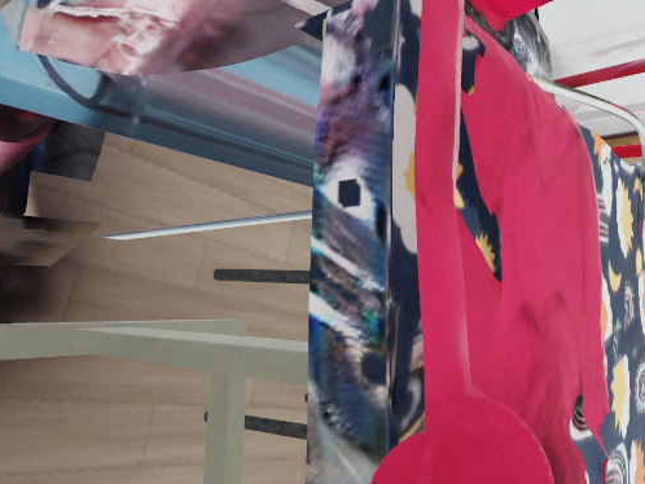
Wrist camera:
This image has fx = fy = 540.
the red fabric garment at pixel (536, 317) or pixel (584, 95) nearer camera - The red fabric garment at pixel (536, 317)
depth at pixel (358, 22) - 146 mm
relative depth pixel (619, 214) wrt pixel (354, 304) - 159 mm
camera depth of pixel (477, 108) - 147 mm
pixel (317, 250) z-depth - 145 mm
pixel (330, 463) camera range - 136 mm
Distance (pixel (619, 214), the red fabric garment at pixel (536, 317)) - 161 mm
